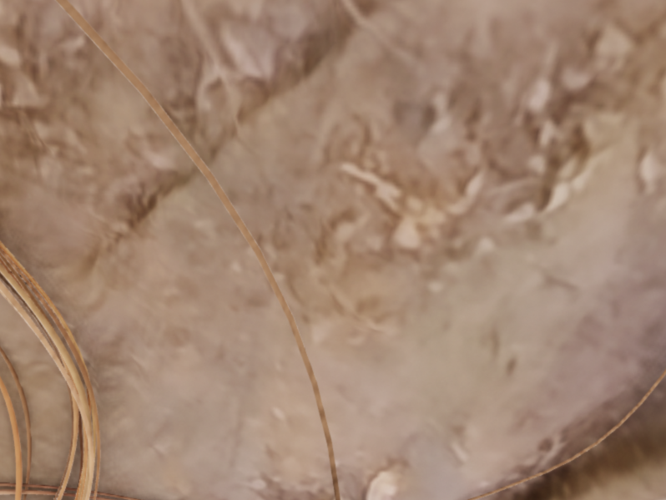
Between pixel (269, 78) and pixel (655, 247), the one closer to the camera is pixel (269, 78).
The depth of pixel (293, 433) minus the depth of pixel (493, 305) comes out to 4.3 cm.
From the lens, pixel (229, 480) is about 33.7 cm away.
